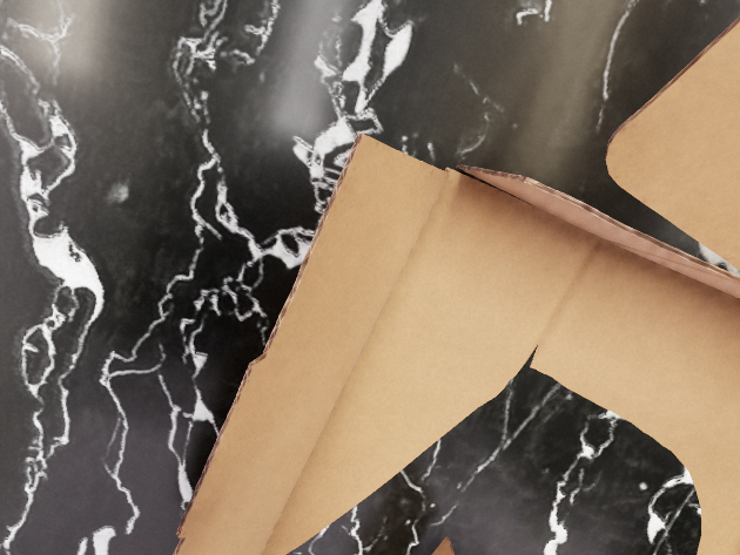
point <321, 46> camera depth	0.180 m
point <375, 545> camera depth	0.227 m
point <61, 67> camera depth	0.169 m
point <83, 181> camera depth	0.178 m
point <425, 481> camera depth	0.224 m
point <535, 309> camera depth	0.211 m
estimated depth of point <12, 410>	0.193 m
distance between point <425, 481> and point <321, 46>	0.160 m
